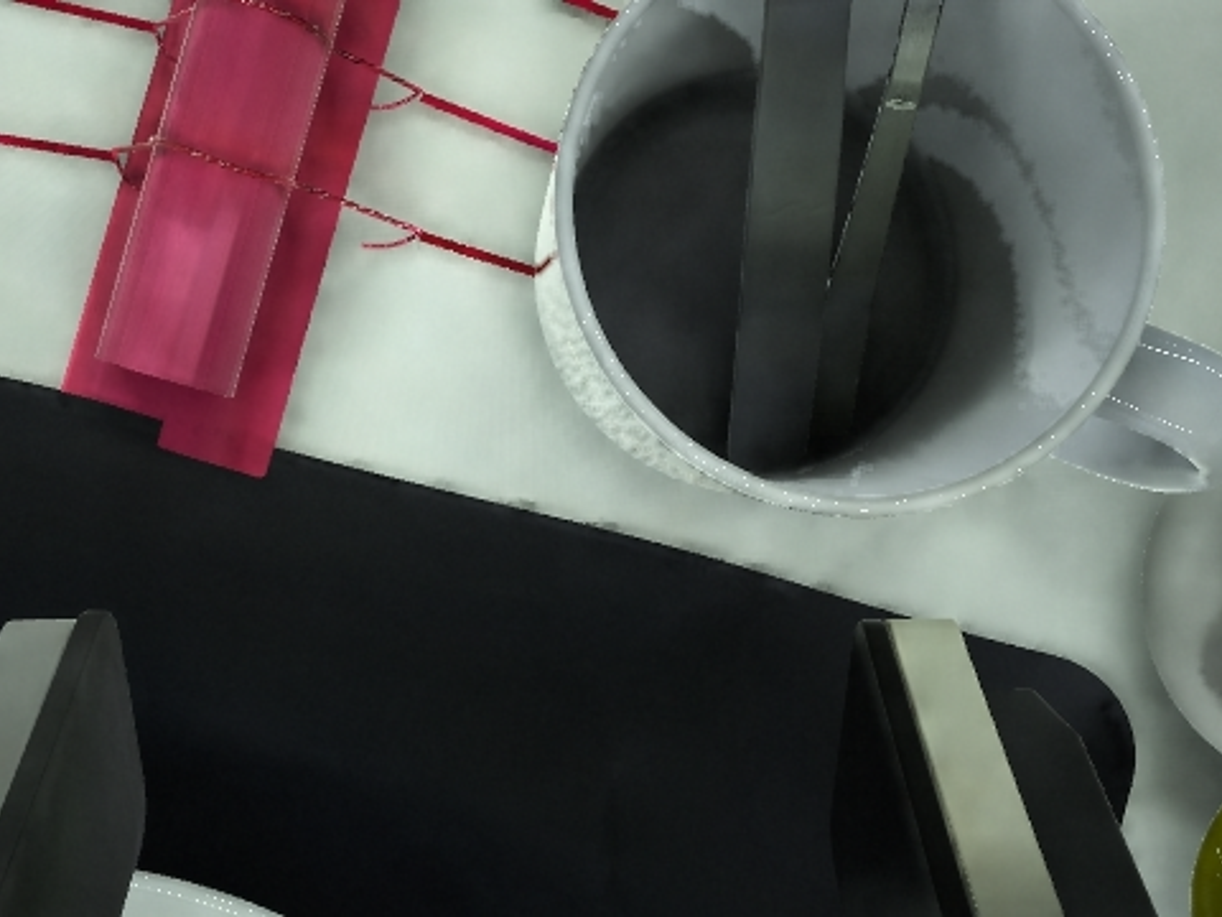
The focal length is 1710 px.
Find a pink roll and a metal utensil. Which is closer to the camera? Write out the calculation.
Pink roll: at (250, 276), depth: about 32.2 cm
Metal utensil: at (813, 34), depth: about 25.4 cm
Depths: 25.4 < 32.2
Closer: metal utensil
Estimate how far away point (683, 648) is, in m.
0.343
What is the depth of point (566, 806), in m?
0.343
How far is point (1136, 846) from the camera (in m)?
0.346
